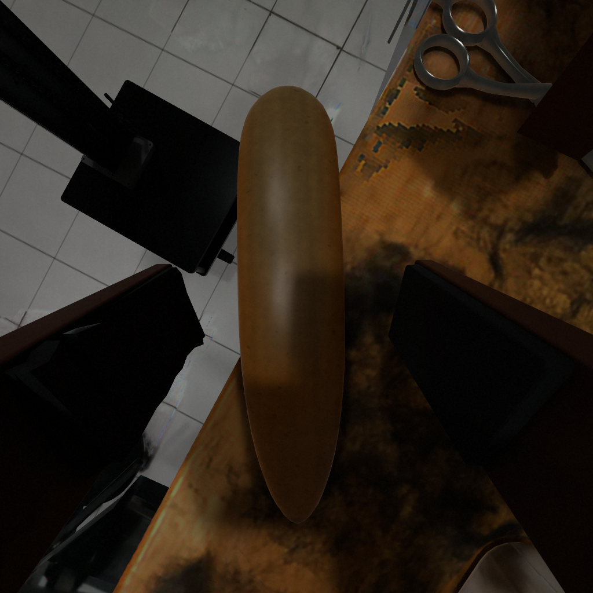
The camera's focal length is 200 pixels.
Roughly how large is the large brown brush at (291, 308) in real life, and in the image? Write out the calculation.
True size: about 13.6 cm
Opposite edges: (285, 85), (297, 523)
Size in the image = sqrt((297 - 285)^2 + (523 - 85)^2) = 438 px
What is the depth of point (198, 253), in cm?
66.8
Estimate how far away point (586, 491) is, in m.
0.02
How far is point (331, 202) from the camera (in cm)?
5.8
